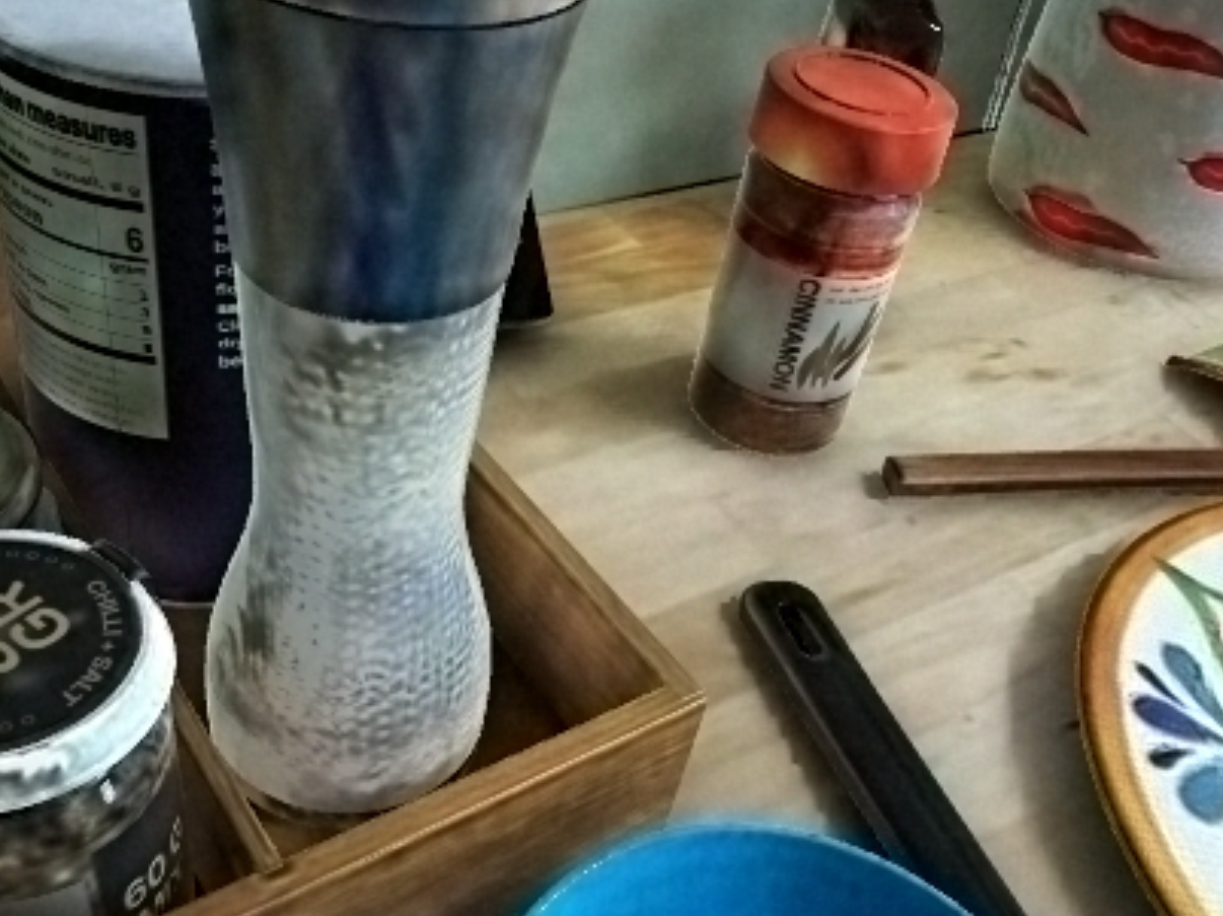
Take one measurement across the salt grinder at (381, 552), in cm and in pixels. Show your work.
Physical size ≈ 4.8 cm
Endpoints: (241, 542), (473, 560)
Size in the image = sqrt((473 - 241)^2 + (560 - 542)^2) = 233 px
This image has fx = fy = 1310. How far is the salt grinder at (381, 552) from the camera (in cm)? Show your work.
Depth = focal length * physical size / size in the image = 1310 * 4.8 / 233 = 27.0 cm
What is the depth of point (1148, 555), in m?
0.398
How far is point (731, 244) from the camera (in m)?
0.404
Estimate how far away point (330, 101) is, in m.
0.182
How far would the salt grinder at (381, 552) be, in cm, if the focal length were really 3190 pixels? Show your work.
Depth = focal length * physical size / size in the image = 3190 * 4.8 / 233 = 65.7 cm
